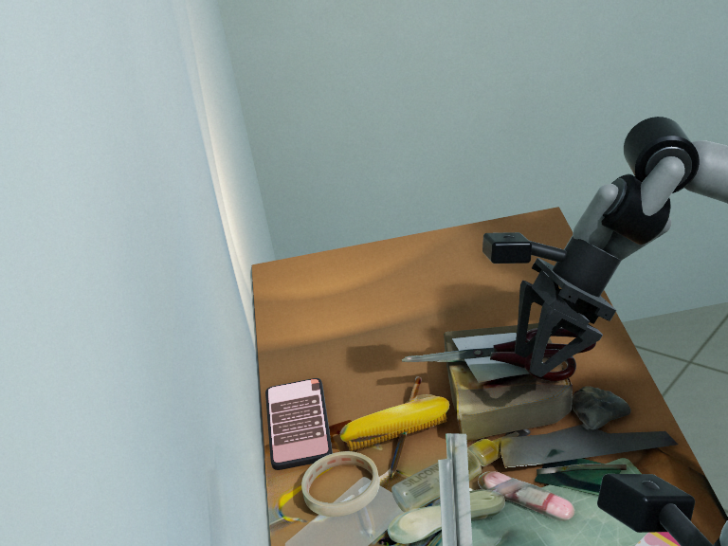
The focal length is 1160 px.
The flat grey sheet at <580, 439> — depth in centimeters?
126 centimeters.
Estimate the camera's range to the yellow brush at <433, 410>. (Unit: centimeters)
130 centimeters.
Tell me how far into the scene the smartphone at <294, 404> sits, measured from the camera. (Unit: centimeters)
138 centimeters.
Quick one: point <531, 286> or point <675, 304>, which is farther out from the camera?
Point <675, 304>.
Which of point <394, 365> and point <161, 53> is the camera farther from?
Point <394, 365>.
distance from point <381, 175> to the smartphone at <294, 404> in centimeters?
105 centimeters.
